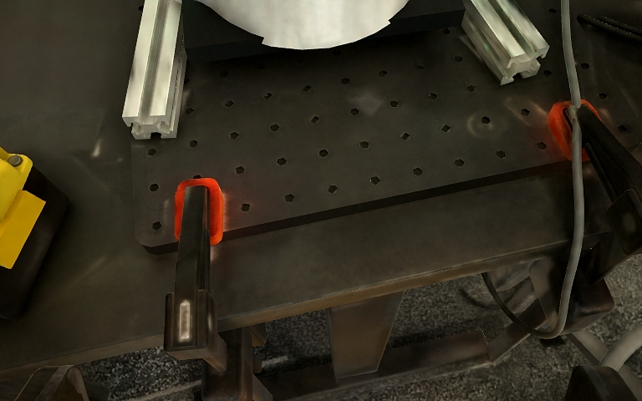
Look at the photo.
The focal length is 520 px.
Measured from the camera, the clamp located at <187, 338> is 0.23 m away.
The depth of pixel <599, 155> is 0.28 m.
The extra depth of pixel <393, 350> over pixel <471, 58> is 0.72 m.
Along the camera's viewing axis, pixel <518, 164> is 0.30 m out.
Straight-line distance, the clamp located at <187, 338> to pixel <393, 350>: 0.89 m.
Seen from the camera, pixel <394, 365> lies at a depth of 1.05 m.
